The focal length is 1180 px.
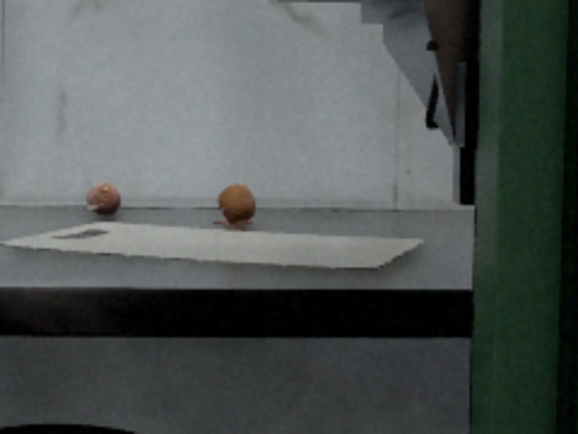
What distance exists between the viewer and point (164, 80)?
4.359 feet

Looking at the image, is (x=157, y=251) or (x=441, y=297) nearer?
(x=441, y=297)

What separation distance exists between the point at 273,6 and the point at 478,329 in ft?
2.655

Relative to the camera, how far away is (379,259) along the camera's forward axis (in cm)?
89.4

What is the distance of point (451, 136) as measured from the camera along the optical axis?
24.05 inches

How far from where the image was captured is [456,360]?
1.409 meters

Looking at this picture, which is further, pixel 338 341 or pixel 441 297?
pixel 338 341

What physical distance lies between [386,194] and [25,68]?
0.436 metres

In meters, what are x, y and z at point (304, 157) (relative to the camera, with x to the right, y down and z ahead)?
(0.017, -0.068, 1.360)

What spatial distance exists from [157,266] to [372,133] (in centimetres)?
56.0

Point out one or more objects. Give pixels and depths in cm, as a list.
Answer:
- white cutting board (350,251): 94.0 cm

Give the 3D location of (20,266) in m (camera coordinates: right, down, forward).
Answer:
(-0.193, 0.036, 0.838)

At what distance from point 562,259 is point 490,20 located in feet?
0.383

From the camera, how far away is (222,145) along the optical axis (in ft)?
4.413

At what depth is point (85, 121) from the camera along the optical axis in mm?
1319

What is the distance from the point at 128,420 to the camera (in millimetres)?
1358

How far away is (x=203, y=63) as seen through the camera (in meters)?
1.333
